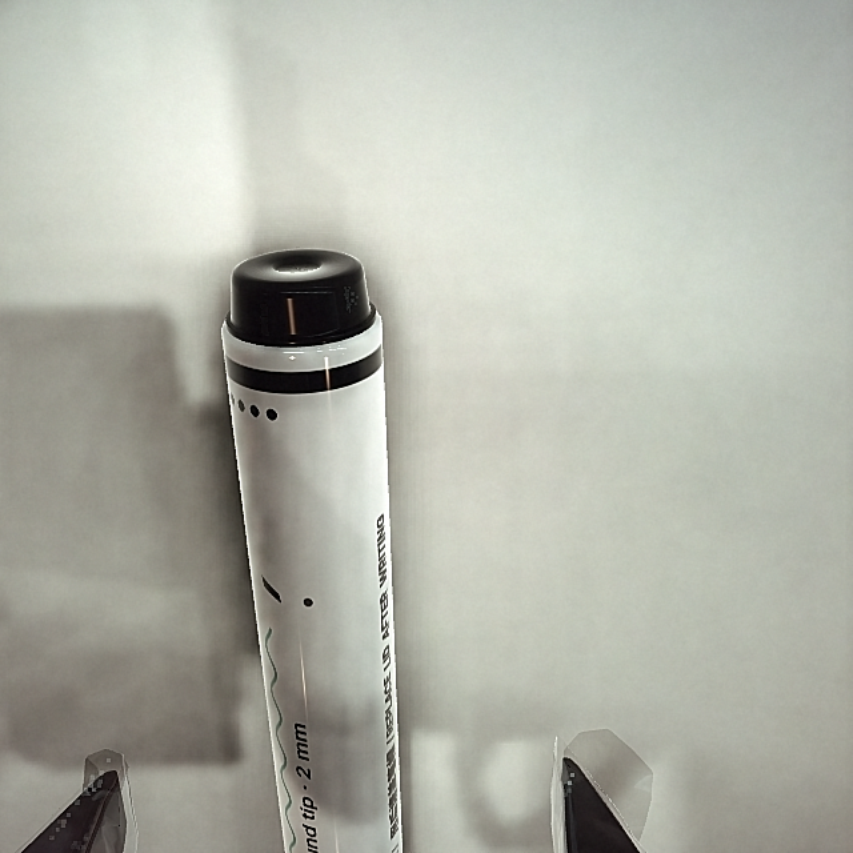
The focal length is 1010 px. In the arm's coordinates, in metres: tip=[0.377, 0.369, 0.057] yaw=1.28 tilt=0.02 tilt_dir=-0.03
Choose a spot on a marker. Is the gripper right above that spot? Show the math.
Marker: pixel (343, 604)
Going straight down, the gripper lands at: (343, 761)
Error right in the picture ≈ 0.001 m
Error up in the picture ≈ 0.021 m
Picture right, in the arm's axes = (cos(yaw), sin(yaw)) = (cos(1.28), sin(1.28)) = (0.287, 0.958)
Picture up, in the arm's axes = (-sin(yaw), cos(yaw)) = (-0.958, 0.287)
Move = error right × picture right + error up × picture up = 0.001 × (0.287, 0.958) + 0.021 × (-0.958, 0.287) = (-0.020, 0.007) m
Target = tip + move = (0.377, 0.369) + (-0.020, 0.007) = (0.357, 0.376) m
Length of the move = √((-0.020)² + 0.007²) = 0.021 m
Lined up (within 0.02 m)? 0.021 ≥ 0.02, so no
